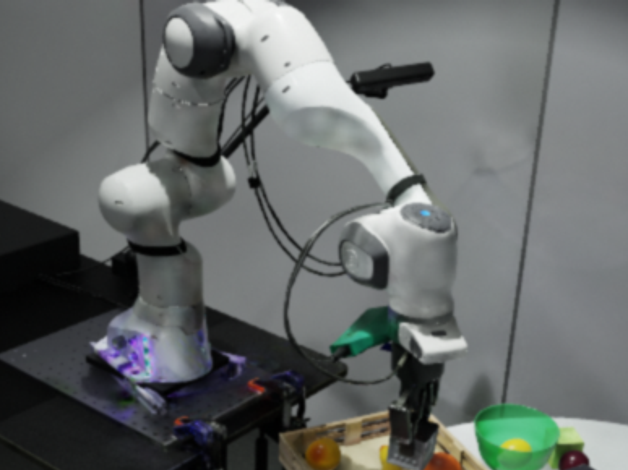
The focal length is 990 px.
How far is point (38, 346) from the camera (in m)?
1.906
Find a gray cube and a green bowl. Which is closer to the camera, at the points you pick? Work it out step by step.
Gray cube: pixel (419, 456), depth ≈ 140.1 cm
Green bowl: pixel (516, 418), depth ≈ 179.7 cm
Compare the depths: 140.1 < 179.7
Answer: gray cube
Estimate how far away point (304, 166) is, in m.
2.806
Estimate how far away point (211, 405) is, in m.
1.759
